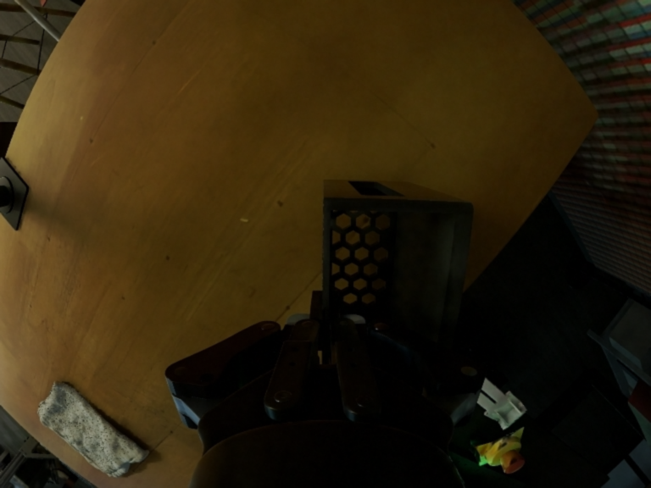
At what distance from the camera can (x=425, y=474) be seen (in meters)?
0.05

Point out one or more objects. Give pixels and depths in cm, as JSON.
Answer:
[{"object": "black basket", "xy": [416, 244], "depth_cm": 22.3}, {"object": "emergency stop button", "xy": [507, 446], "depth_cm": 40.2}, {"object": "white bracket", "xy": [508, 404], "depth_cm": 45.0}, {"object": "speckled towel", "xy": [107, 449], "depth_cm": 39.2}]

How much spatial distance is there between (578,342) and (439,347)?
1.98 metres

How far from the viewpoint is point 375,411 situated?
0.09m

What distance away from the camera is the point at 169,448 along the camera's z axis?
0.41 meters

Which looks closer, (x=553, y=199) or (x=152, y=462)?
(x=152, y=462)

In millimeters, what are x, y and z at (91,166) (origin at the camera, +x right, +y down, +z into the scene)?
(-275, -91, 299)

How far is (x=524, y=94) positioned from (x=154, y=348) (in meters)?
0.54

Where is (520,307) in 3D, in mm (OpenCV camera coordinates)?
(933, 305, 1316)

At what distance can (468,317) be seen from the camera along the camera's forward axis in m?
1.32

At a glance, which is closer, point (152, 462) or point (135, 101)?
point (135, 101)

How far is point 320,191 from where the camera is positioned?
12.34 inches

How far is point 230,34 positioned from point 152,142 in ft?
0.46

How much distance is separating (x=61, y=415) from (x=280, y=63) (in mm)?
684

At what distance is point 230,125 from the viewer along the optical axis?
0.29m

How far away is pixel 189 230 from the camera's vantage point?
1.054 ft

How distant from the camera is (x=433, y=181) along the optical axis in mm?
312

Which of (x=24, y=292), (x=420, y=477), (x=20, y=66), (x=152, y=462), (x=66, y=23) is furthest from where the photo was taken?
(x=66, y=23)
